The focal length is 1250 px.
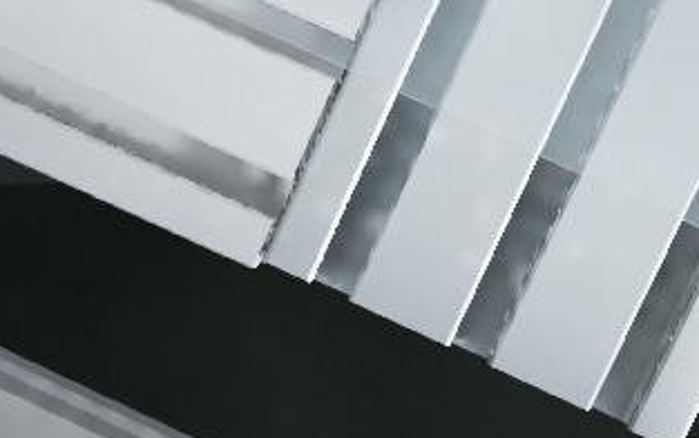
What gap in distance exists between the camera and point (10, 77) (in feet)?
0.846

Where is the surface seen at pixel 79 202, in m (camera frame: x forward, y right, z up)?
(1.017, -0.221, 0.014)

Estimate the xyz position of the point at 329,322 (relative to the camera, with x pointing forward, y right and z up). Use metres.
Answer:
(1.010, -0.016, -0.084)

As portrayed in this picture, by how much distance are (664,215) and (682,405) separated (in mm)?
37

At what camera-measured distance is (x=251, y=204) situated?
0.256m

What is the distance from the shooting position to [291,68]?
0.246 m

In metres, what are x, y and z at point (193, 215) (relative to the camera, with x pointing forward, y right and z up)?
(0.248, -0.031, 0.001)

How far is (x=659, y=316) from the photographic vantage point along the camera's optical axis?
253 mm

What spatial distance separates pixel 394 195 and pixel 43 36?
0.077 metres

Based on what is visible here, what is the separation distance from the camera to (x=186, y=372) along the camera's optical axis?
3.338ft

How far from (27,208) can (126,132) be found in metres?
0.793

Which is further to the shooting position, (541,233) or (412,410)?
(412,410)

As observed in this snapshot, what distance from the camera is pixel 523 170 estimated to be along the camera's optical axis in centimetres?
24.4

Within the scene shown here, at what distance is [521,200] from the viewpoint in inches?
9.98

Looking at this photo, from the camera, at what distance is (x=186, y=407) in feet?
3.341

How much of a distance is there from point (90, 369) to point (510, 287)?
81.3 cm

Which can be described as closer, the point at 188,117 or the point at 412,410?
the point at 188,117

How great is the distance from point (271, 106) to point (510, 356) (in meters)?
0.068

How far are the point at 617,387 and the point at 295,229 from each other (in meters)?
0.072

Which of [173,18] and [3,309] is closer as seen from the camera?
[173,18]

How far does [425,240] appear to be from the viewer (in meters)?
0.246
